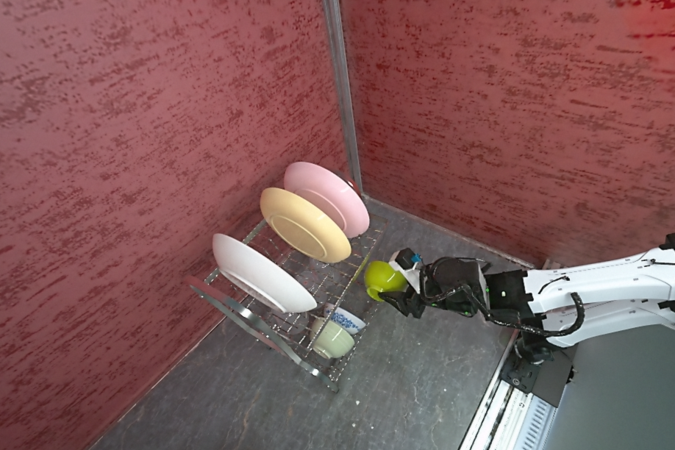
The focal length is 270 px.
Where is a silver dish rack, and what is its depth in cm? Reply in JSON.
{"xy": [214, 294], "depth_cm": 40.0}
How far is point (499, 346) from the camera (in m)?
0.71
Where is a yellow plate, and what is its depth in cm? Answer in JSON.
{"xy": [280, 215], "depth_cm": 46.1}
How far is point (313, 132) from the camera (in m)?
0.83
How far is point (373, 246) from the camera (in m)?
0.53
